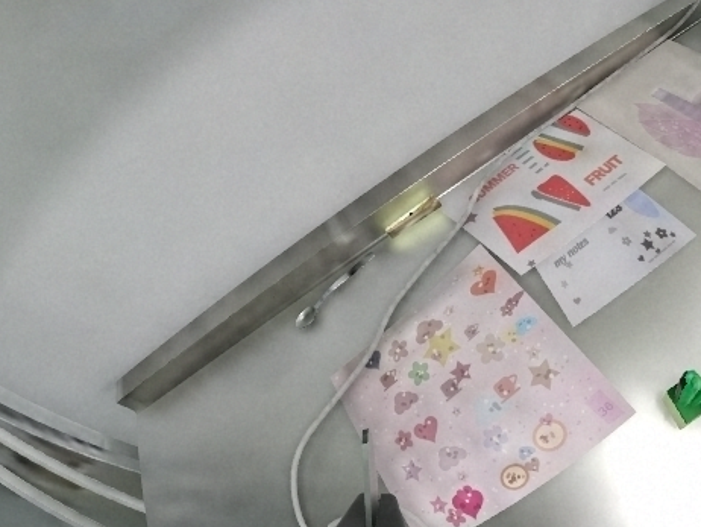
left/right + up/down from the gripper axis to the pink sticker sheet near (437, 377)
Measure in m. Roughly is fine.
0.03 m right, then 0.12 m down.

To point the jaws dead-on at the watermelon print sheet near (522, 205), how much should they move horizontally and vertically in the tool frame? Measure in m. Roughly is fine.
0.13 m right, then 0.02 m up.

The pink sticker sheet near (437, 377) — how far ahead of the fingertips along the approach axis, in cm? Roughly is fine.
26 cm.

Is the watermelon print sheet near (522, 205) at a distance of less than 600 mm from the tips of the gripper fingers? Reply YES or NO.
YES.

